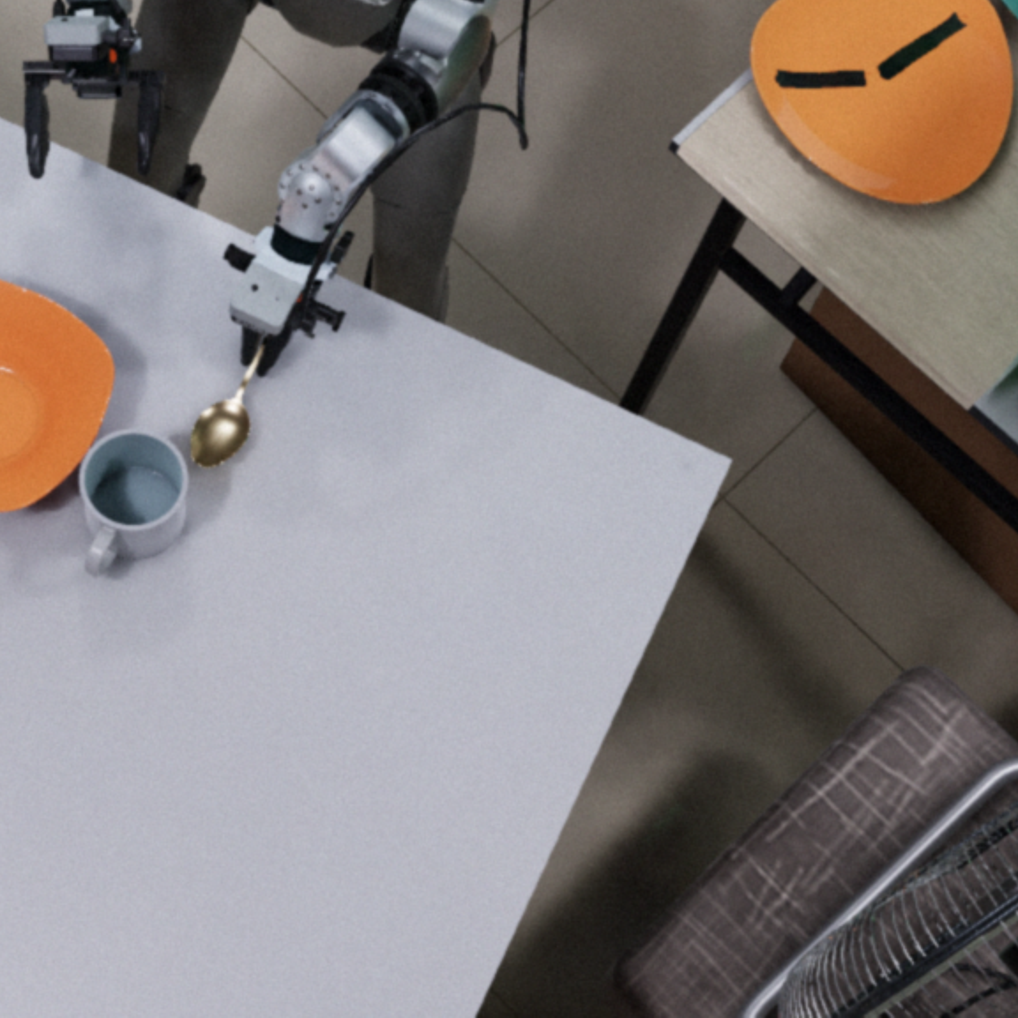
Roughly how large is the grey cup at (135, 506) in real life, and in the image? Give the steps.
Real size ≈ 11.1 cm
Edge pixels: (130, 429), (139, 558)
Apparent size = sqrt((139 - 130)^2 + (558 - 429)^2) = 129 px
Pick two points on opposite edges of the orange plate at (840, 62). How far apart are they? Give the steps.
Real size ≈ 23.6 cm
Edge pixels: (756, 85), (1012, 85)
Apparent size = 1012 - 756 = 256 px
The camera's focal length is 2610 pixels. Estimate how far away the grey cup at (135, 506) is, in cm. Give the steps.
Depth = focal length * real size / apparent size = 2610 * 11.1 / 129 = 224.6 cm
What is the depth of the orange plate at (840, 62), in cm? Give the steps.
Depth = focal length * real size / apparent size = 2610 * 23.6 / 256 = 240.6 cm
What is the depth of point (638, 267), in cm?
311.3
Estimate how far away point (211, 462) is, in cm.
215.6
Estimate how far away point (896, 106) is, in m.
2.354
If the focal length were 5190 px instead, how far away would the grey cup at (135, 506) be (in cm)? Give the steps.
Depth = focal length * real size / apparent size = 5190 * 11.1 / 129 = 446.6 cm
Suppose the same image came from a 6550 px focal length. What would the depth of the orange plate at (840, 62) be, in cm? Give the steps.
Depth = focal length * real size / apparent size = 6550 * 23.6 / 256 = 603.8 cm
